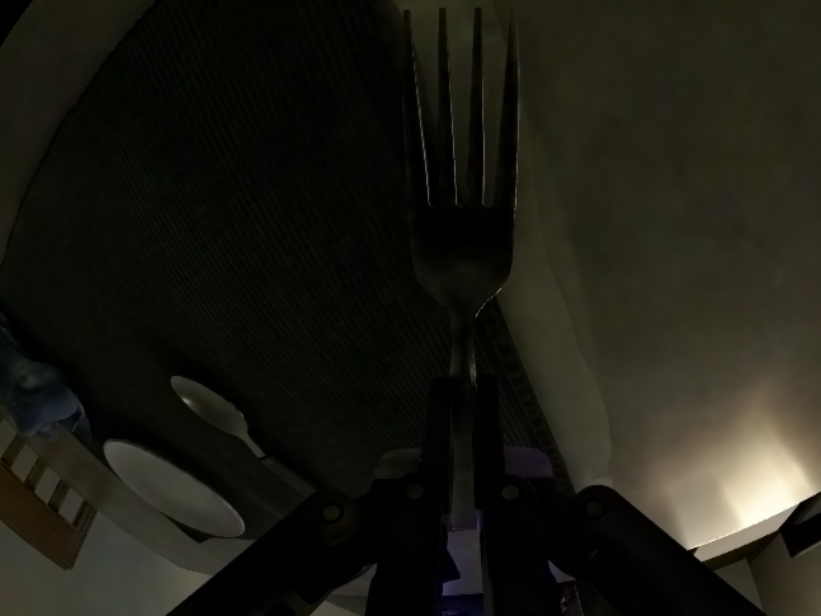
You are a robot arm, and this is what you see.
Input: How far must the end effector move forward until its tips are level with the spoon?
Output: ~2.9 centimetres
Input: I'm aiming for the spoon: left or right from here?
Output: left
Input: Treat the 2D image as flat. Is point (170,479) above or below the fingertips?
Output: below
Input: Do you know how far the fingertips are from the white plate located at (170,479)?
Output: ~28.3 centimetres
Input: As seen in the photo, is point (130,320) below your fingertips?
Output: no
